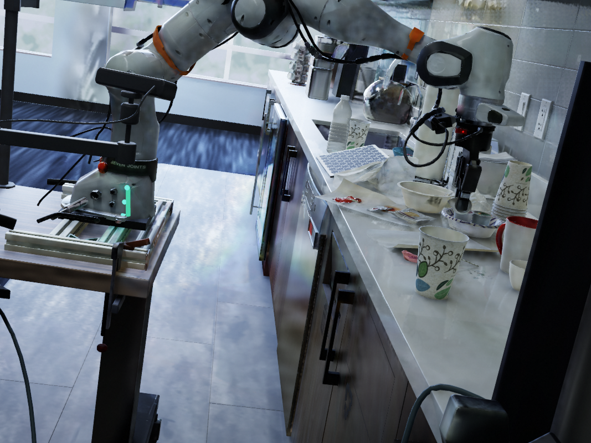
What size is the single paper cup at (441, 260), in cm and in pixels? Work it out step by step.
Real size ≈ 13.4 cm
Edges: (439, 300), (444, 227)
Size in the image = sqrt((444 - 439)^2 + (300 - 227)^2) = 73 px
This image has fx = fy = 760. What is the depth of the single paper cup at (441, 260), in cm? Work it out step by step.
Depth = focal length * real size / size in the image = 760 * 13.4 / 73 = 139.5 cm
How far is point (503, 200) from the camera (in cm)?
194.9
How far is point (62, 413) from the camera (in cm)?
238.8
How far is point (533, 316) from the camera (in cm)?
74.5
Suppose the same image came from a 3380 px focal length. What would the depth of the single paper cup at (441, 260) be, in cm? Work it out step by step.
Depth = focal length * real size / size in the image = 3380 * 13.4 / 73 = 620.4 cm
